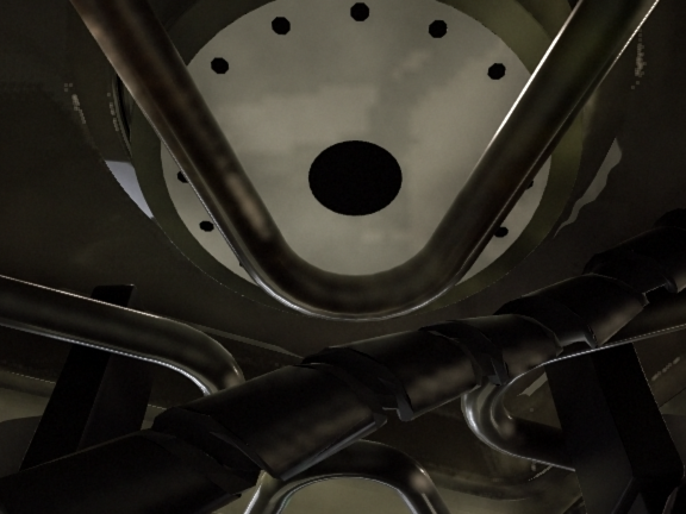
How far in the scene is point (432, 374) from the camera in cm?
6.4

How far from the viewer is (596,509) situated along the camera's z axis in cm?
10.1

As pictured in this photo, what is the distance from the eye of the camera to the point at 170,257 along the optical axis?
17.4cm

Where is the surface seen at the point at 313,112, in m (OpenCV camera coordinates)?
(-0.005, -0.025, 0.113)

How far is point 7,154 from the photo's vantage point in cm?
15.2

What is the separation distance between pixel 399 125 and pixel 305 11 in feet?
0.085

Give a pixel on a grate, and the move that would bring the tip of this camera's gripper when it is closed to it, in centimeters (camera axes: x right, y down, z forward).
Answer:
(185, 121), offset (-2.0, -2.1, -5.3)

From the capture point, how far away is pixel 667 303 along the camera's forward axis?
0.094 metres

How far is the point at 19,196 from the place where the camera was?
0.528ft

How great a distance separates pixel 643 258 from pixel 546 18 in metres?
0.043

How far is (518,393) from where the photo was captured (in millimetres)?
216

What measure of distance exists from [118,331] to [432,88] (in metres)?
0.064

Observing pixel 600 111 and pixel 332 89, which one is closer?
pixel 332 89

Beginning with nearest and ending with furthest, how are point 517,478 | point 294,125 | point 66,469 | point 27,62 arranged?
point 66,469 → point 294,125 → point 27,62 → point 517,478

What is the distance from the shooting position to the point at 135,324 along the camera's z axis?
98mm

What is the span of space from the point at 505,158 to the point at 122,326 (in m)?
0.061

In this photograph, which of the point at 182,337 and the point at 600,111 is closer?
the point at 182,337

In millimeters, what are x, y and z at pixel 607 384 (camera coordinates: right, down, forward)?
(40, 19, 97)
